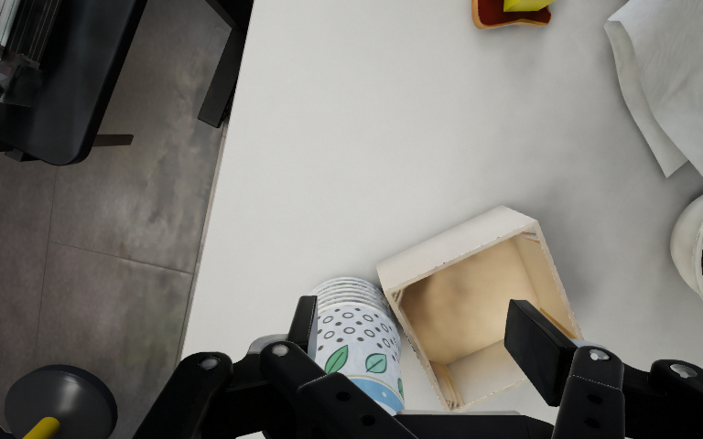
The picture puts pixel (x=664, y=336) at a depth of 40cm.
The picture puts pixel (x=370, y=225) at a depth of 36cm.
The picture puts pixel (x=409, y=433) at a depth of 8cm.
The picture puts pixel (x=116, y=186) at a depth of 118cm.
The picture puts pixel (x=349, y=162) at a depth of 34cm.
The picture puts pixel (x=213, y=122) at a depth of 105cm.
